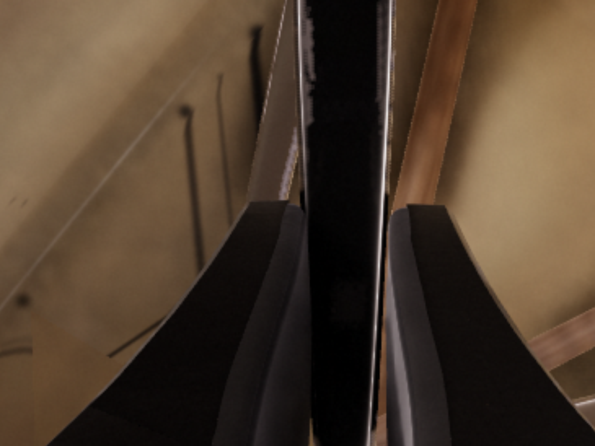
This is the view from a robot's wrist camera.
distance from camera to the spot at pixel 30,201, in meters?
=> Its depth is about 0.206 m.
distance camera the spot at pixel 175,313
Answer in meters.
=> The depth is 0.084 m.
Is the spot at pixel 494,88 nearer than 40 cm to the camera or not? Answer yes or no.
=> Yes.
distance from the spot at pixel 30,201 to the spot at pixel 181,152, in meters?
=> roughly 0.034 m
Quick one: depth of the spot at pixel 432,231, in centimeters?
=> Around 9.8 cm.
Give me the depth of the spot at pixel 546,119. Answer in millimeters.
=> Somewhere near 232 mm.
